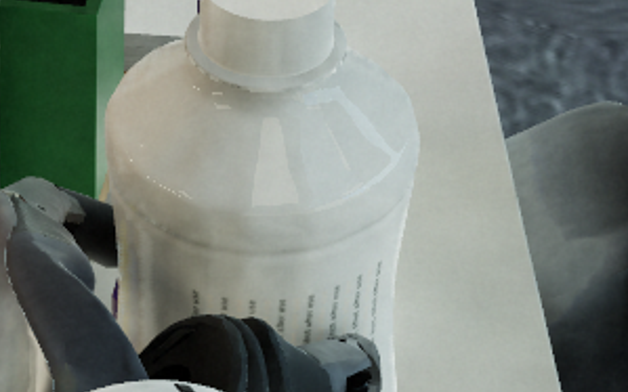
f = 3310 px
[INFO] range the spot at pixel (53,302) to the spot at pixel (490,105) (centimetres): 36.2
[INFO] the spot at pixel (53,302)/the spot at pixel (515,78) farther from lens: spot at pixel (515,78)
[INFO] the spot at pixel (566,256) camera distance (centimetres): 92.8
